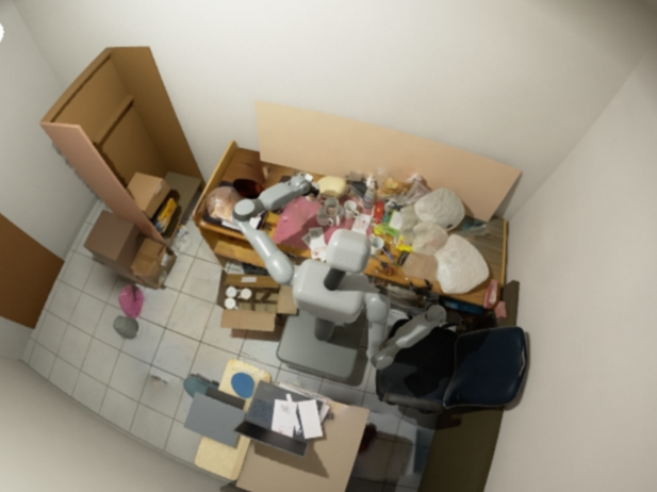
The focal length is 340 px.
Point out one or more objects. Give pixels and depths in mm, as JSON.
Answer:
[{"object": "brown cardboard box", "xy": [261, 318], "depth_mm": 2400}, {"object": "black office chair", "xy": [478, 376], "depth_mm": 1756}, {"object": "brown carton", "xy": [121, 245], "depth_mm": 2355}, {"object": "white plastic bag", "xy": [458, 269], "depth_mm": 1988}]

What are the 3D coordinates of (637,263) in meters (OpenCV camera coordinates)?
(1.172, 0.066, 0.932)

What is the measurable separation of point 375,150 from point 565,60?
49.12 inches

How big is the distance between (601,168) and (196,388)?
274.9cm

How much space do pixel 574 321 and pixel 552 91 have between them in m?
1.092

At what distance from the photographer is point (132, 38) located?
1654 mm

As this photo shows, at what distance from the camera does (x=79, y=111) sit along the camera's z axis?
171.1 cm

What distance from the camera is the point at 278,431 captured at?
5.384 ft

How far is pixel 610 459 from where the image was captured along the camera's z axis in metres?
0.730

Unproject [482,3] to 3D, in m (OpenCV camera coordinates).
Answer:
(0.651, -1.002, 1.081)

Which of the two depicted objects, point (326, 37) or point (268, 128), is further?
point (268, 128)

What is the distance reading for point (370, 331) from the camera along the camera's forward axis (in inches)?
60.55

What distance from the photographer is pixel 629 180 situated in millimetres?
1040

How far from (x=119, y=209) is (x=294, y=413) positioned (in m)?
1.928

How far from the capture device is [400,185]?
208.1 cm

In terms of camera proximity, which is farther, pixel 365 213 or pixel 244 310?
pixel 244 310

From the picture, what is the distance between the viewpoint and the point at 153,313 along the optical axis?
2.681m

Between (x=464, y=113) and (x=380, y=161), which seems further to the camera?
(x=380, y=161)
